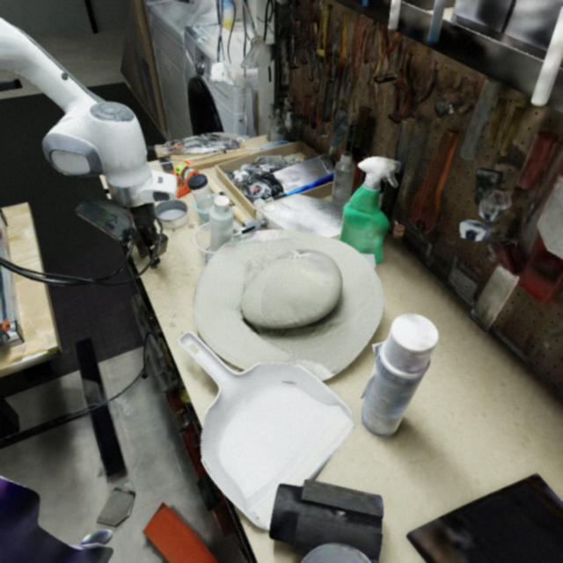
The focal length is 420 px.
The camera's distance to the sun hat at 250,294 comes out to 0.837m.
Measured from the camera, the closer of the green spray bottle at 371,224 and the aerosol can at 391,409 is the aerosol can.
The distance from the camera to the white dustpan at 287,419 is 0.750m.
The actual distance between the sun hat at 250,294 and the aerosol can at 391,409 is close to 0.341m.
